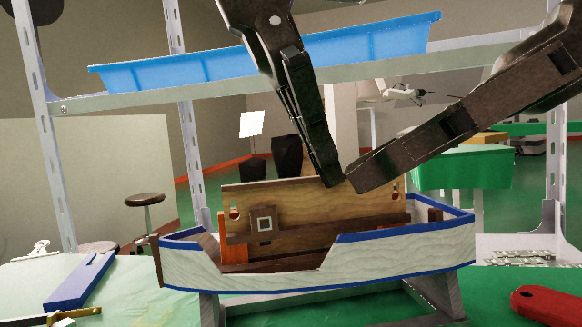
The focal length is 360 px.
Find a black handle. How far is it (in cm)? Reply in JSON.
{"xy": [18, 322], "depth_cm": 40.5}
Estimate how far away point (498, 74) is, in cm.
20.8
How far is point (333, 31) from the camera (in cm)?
48.9
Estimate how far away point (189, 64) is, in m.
0.572
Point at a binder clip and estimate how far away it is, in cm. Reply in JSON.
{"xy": [39, 249], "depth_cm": 68.9}
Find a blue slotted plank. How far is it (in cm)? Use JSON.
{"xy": [74, 298], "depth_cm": 46.0}
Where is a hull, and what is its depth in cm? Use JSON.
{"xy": [446, 249], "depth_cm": 33.1}
